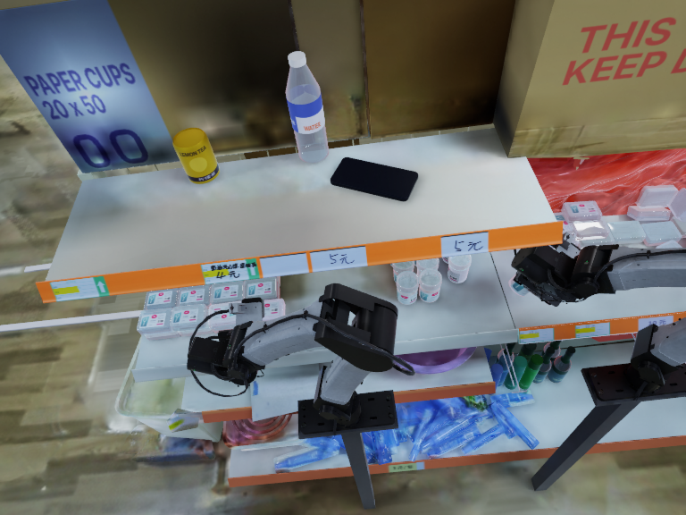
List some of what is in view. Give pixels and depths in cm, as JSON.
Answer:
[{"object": "shelf", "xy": [191, 225], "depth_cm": 88.9}, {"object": "box", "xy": [665, 192], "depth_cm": 119.8}, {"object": "yellow can", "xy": [191, 152], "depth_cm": 88.9}, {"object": "black phone", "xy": [368, 177], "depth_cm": 90.7}]

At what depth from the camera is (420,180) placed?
2.968ft

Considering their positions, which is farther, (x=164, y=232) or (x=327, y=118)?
(x=327, y=118)

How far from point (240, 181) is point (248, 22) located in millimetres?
292

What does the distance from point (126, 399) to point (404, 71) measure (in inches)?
57.94

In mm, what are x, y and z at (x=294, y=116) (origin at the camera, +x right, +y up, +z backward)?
(-90, 259, -874)

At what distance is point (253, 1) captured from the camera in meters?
0.764

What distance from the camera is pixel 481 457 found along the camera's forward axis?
1.683 m

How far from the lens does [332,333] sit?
65.5 centimetres

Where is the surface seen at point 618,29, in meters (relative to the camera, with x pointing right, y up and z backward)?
(0.409, 0.339, -0.705)

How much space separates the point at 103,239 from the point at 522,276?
0.827 metres

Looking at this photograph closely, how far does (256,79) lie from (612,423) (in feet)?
3.681

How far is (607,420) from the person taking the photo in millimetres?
1128

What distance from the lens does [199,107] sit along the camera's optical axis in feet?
2.973

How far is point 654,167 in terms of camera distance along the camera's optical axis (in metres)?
1.138

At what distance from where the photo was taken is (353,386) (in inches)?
32.51

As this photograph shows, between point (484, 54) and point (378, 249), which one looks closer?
point (378, 249)
